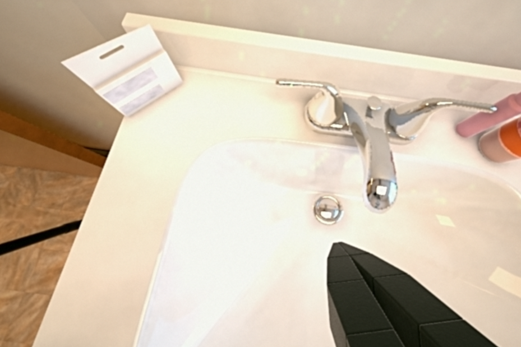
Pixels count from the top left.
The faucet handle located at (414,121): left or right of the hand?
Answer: right
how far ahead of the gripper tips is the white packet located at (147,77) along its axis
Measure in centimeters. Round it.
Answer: 13cm
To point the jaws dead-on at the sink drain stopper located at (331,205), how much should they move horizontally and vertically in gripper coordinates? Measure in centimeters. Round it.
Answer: right: 7cm, then down: 4cm
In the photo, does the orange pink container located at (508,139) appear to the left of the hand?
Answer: nope
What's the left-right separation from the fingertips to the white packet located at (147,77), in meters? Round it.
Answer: left: 0.18m
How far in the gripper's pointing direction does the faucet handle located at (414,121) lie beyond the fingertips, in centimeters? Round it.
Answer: 12cm
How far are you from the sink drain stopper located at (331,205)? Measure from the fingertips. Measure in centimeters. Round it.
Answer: 27cm
